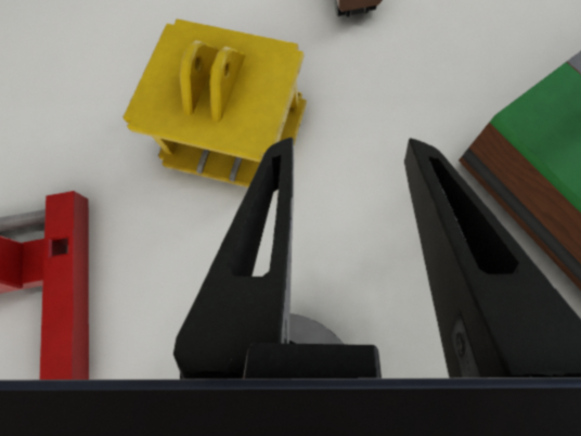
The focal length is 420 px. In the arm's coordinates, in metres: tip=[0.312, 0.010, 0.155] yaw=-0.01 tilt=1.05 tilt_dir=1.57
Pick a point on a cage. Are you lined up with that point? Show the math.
Cage: at (192, 65)
Going straight down, the gripper lands at: (338, 229)
Gap right in the image ~ -0.061 m
Gap up in the image ~ 0.053 m
Image right, in the arm's axes = (cos(yaw), sin(yaw)) = (cos(-0.01), sin(-0.01)) = (1.000, -0.010)
Image up, in the arm's axes = (-sin(yaw), cos(yaw)) = (0.010, 1.000)
Move = gap right * image right + gap up * image up = -0.061 * (1.000, -0.010) + 0.053 * (0.010, 1.000) = (-0.060, 0.054) m
New position = tip + move = (0.312, 0.010) + (-0.060, 0.054) = (0.252, 0.064) m
Length of the move = sqrt((-0.060)**2 + 0.054**2) = 0.081 m
Lined up (within 0.02 m)? 0.081 >= 0.02, so no
